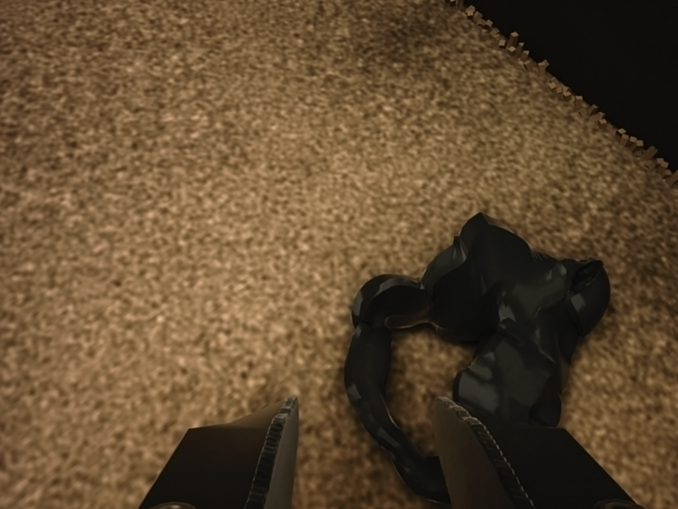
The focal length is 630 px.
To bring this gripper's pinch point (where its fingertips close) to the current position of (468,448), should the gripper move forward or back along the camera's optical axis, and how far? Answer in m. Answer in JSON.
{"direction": "back", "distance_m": 0.034}

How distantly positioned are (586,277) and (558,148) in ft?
0.197

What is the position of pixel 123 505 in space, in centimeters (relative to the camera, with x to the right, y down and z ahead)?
(-4.6, 5.4, 13.5)

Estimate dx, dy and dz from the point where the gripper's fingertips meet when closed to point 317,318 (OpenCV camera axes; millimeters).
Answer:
(-11, -15, 37)

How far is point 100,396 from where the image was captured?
0.145m

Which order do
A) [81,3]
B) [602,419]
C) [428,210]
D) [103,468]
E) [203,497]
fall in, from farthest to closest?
[81,3] > [428,210] > [602,419] > [103,468] > [203,497]

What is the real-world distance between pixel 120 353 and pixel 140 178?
0.166 feet

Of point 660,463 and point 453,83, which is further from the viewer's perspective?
point 453,83

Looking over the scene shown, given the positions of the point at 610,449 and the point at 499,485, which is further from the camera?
the point at 610,449

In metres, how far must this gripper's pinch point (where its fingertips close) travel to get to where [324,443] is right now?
0.027

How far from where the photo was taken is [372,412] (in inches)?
5.39

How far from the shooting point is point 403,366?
0.521 ft

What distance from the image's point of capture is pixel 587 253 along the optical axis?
0.600 ft

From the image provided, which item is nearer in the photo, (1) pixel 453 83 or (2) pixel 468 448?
(2) pixel 468 448

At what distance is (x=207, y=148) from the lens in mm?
182

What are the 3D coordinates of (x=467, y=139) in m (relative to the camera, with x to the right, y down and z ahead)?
(0.041, -0.036, 0.197)

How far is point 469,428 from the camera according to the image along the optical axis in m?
0.090

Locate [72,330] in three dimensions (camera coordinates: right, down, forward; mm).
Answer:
(-64, 18, 152)

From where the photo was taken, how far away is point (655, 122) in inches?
7.70

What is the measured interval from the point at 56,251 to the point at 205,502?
113 mm

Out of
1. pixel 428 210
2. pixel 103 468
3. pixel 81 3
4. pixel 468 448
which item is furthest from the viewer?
pixel 81 3

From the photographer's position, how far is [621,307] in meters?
0.176

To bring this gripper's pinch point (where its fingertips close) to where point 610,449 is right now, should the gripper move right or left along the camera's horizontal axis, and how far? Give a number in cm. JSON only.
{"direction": "right", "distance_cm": 6.2}

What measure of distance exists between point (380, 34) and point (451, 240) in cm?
8.1

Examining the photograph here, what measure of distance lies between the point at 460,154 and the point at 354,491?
105 mm

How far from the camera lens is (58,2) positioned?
20.2cm

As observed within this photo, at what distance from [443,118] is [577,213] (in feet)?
0.166
